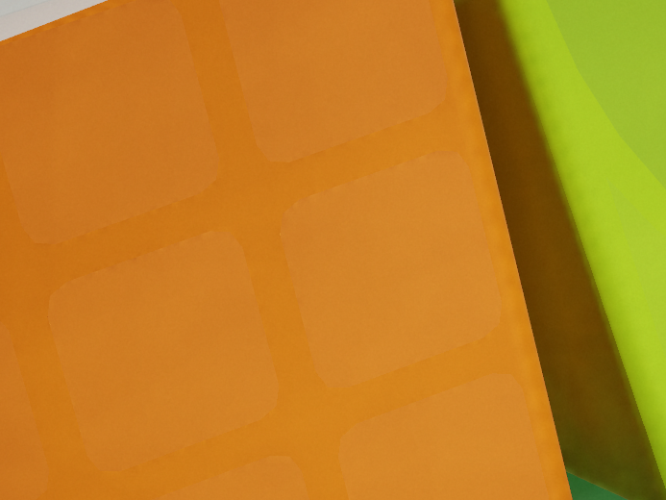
distance from camera to point (x=181, y=265), in m?
0.094 m
distance from camera to point (x=155, y=79), in m?
0.092 m
distance from camera to point (x=49, y=472), in m?
0.093 m
distance from camera to point (x=158, y=464), in m?
0.094 m
distance from camera to point (x=381, y=452), in m?
0.096 m
distance from camera to point (x=185, y=184), in m?
0.093 m
